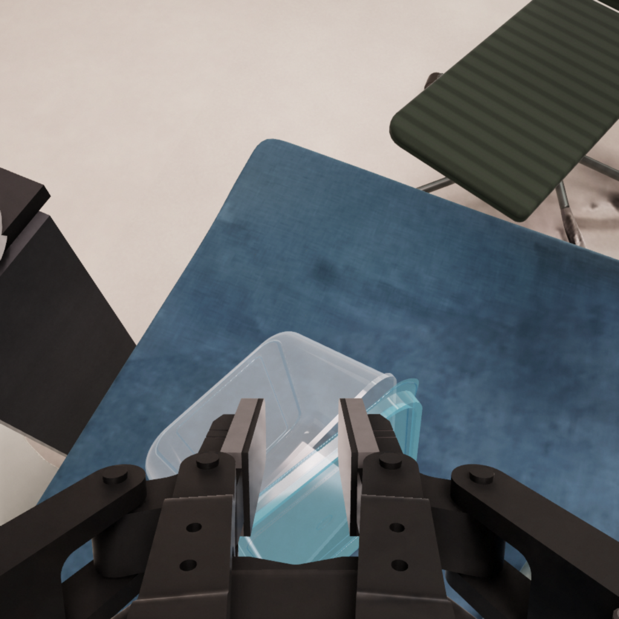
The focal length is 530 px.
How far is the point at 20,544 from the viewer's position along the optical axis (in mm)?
89

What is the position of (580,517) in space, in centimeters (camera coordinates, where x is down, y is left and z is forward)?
(12.4, -16.2, 31.8)

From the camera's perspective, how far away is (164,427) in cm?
33.2

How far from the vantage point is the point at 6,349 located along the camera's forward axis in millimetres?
413

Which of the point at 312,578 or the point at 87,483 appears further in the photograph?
the point at 87,483

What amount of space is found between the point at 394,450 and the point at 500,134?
2.616 ft

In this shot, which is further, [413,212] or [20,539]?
[413,212]

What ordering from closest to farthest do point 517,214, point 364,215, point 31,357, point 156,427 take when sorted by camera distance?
point 156,427 → point 364,215 → point 31,357 → point 517,214

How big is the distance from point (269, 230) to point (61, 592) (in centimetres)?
32.6

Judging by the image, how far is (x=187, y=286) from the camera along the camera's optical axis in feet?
1.234

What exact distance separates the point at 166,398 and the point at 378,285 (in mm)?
165

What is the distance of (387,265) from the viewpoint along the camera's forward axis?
1.281ft

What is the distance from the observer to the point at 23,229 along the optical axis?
39.4 cm

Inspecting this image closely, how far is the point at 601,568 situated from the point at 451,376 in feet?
0.901

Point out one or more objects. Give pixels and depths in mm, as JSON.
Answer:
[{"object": "chair", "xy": [534, 76], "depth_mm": 878}]

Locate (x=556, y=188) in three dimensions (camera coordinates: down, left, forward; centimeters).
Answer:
(-28.0, -57.1, 122.8)

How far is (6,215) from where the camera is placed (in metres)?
0.383

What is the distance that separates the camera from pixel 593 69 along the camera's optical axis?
891mm
